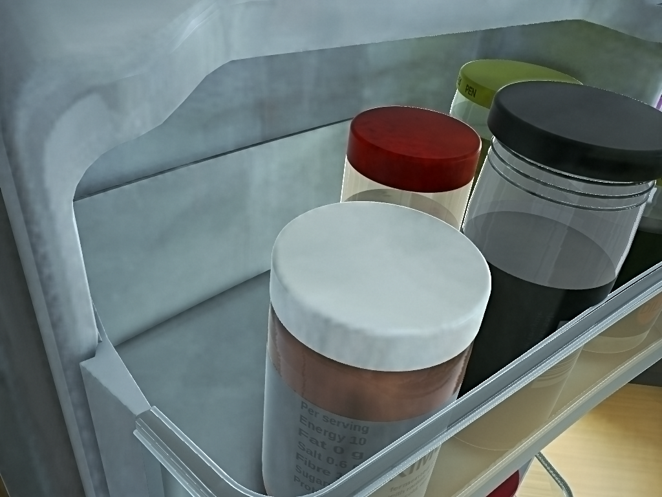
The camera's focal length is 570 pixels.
From the camera's viewpoint, the closer of point column 239, row 427 and point column 260, row 296 is point column 239, row 427.
Comparing how far point column 205, row 177 and point column 317, row 351 are from the camera, the nearer is point column 317, row 351.
Between point column 549, row 15 and point column 283, row 430, the nearer to the camera turns out to be point column 283, row 430.
In camera coordinates, point column 567, row 156 has a depth of 19cm.
From point column 239, row 427 to point column 317, row 351 it is 13cm.
The straight-line distance between point column 260, row 296 and point column 205, row 177 is 9cm.
The real-world distance between point column 567, row 156 and point column 283, row 430 is approximately 14cm.
